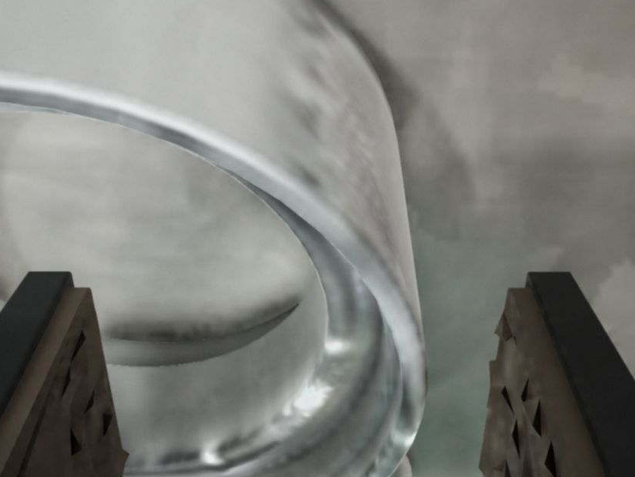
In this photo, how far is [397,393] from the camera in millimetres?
78

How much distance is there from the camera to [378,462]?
82 mm

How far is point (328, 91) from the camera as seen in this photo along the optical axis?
72 mm

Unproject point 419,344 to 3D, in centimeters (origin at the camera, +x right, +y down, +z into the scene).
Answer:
(0.9, 1.0, 7.0)

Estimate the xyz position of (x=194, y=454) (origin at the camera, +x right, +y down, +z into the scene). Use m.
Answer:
(-0.016, 0.028, 0.100)

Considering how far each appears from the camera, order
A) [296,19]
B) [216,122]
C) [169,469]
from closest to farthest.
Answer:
[216,122]
[296,19]
[169,469]

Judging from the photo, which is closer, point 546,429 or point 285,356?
point 546,429

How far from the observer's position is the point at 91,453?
2.87 inches

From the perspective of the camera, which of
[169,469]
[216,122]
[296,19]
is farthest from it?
[169,469]

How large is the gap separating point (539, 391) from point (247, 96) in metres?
0.03

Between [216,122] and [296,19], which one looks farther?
[296,19]

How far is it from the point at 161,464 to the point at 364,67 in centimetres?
5.7

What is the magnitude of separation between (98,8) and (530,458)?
51mm

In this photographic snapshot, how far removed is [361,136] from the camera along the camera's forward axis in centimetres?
7.4

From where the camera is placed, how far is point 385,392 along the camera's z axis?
8.1 cm

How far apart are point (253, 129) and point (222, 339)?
70mm

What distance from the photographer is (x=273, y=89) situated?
0.211ft

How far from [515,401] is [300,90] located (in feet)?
0.11

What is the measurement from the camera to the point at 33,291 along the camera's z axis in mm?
70

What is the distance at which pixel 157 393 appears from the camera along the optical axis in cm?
10.9

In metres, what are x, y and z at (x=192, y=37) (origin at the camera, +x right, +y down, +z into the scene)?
(-0.010, -0.016, 0.063)

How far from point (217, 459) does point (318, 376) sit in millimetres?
21

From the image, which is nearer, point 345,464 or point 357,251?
point 357,251
